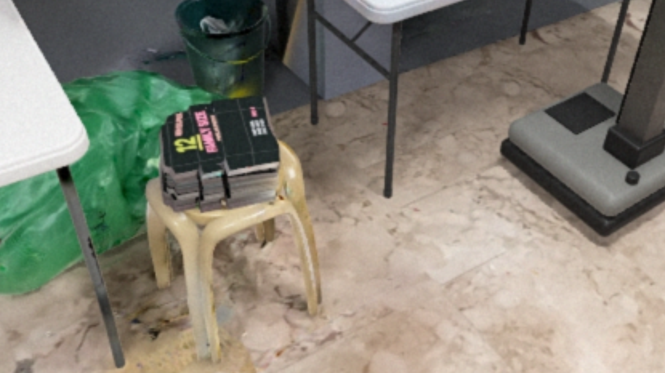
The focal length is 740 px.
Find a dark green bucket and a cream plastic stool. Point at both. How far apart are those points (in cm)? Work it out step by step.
Dark green bucket: pixel (226, 76), depth ≈ 251.2 cm
Cream plastic stool: pixel (297, 207), depth ≈ 180.3 cm
Difference in the image plane ≈ 53.5 cm
Depth difference = 251.2 − 180.3 = 70.9 cm
Distance = √(difference in the image plane² + depth difference²) = √(53.5² + 70.9²) = 88.8 cm
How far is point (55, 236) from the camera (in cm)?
201.8
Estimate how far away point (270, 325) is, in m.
1.972
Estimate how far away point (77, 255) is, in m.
2.045
